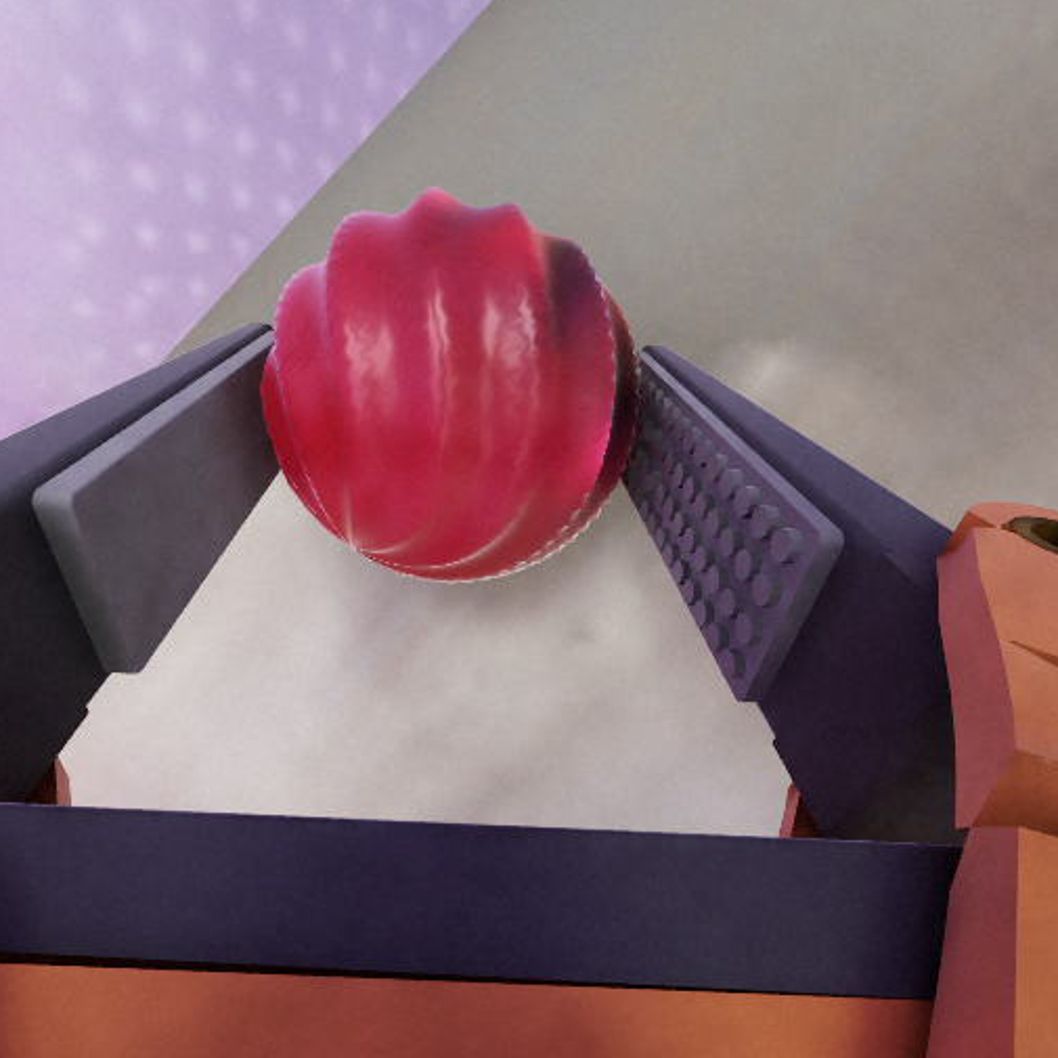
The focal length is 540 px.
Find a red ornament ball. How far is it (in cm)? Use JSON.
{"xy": [428, 359], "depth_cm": 6.3}
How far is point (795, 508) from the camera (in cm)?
4.8
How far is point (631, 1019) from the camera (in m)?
0.016
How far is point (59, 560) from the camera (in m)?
0.046
